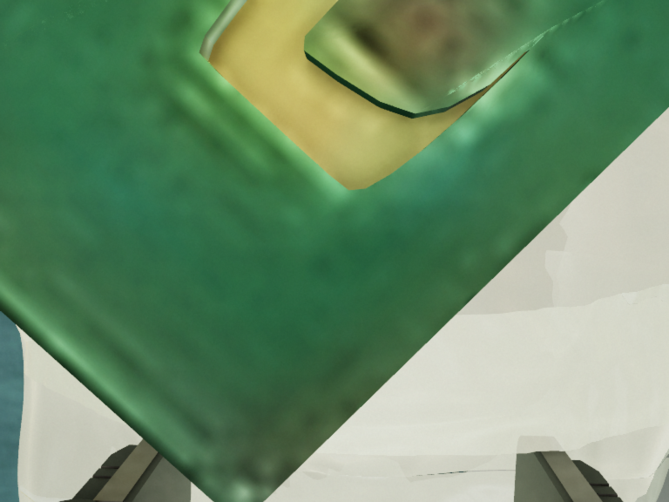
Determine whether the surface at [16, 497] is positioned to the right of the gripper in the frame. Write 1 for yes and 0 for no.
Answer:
0
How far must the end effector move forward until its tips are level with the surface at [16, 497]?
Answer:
41 mm more.
